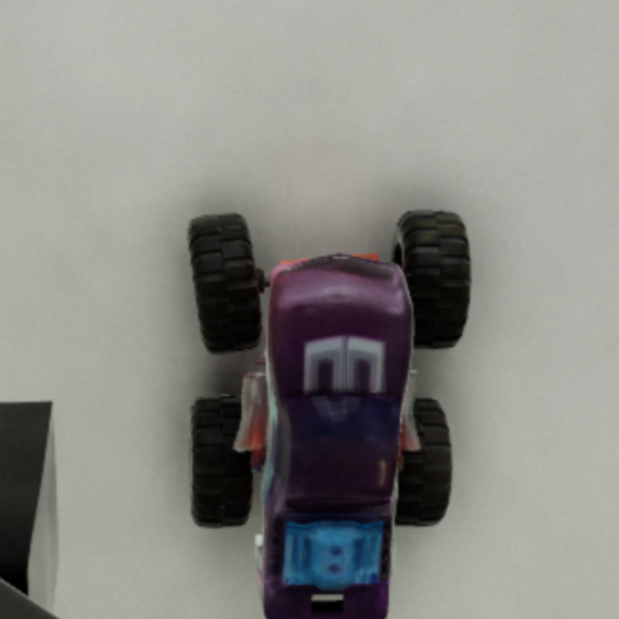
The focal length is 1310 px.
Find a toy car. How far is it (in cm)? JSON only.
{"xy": [334, 348], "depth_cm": 23.1}
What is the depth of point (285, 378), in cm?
23.4
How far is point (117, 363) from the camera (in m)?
0.280
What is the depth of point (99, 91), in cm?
25.7
